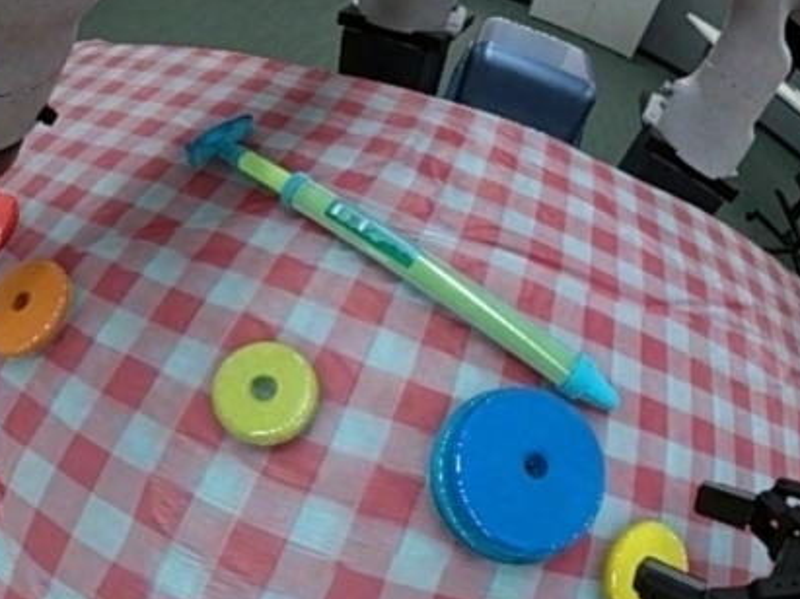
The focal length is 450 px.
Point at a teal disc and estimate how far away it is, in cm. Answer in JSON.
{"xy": [452, 516], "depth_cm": 24.2}
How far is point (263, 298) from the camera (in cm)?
31.3
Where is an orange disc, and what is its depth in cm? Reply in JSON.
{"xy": [24, 327], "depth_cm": 25.7}
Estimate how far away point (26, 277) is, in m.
0.277
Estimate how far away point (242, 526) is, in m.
0.238
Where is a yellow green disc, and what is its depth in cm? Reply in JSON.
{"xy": [281, 376], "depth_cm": 27.0}
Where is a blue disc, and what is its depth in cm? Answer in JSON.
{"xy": [530, 417], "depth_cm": 26.4}
